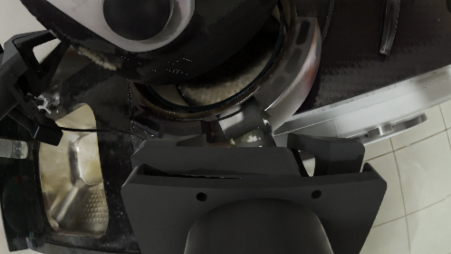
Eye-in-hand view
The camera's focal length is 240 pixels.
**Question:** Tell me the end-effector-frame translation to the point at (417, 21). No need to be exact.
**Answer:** right 27 cm, up 12 cm, forward 14 cm

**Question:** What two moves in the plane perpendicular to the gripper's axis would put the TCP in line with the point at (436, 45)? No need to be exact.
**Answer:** right 29 cm, up 9 cm

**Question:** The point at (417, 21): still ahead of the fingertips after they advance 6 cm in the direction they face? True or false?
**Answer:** true

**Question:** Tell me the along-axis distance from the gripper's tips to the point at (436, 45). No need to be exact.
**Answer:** 11 cm

